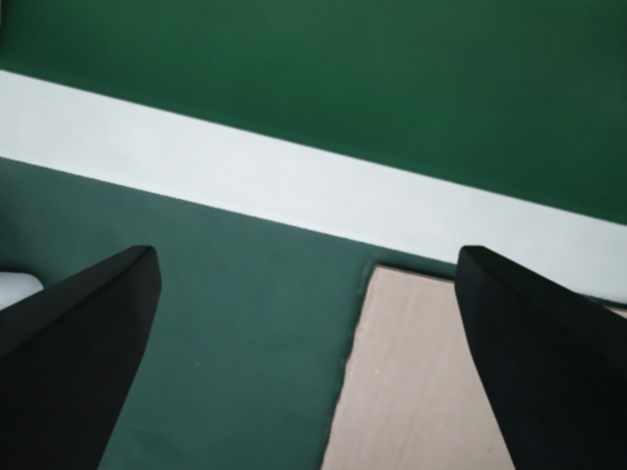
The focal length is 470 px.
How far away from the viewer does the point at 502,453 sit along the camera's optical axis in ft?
0.911

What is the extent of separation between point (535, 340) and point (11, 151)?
23.9 cm

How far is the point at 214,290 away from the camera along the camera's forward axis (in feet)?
0.807

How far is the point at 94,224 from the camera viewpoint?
0.234 meters

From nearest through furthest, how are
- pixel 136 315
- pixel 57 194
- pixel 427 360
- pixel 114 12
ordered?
1. pixel 136 315
2. pixel 114 12
3. pixel 57 194
4. pixel 427 360

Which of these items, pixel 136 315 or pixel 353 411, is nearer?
pixel 136 315

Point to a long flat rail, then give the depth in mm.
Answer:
[285, 169], 222 mm

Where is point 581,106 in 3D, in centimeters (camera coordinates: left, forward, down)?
(-12.2, 21.2, -5.8)

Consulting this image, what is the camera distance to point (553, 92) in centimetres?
21.0

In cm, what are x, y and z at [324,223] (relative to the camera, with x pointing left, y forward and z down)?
(-0.6, 23.2, -0.6)

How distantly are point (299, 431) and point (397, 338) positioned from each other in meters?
0.087

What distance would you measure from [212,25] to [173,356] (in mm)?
173

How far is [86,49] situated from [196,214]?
0.087m

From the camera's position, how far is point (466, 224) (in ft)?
0.758

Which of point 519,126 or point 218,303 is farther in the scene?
point 218,303

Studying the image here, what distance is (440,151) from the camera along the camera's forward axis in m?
0.220

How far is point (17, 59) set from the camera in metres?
0.208

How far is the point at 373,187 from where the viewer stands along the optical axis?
225 mm
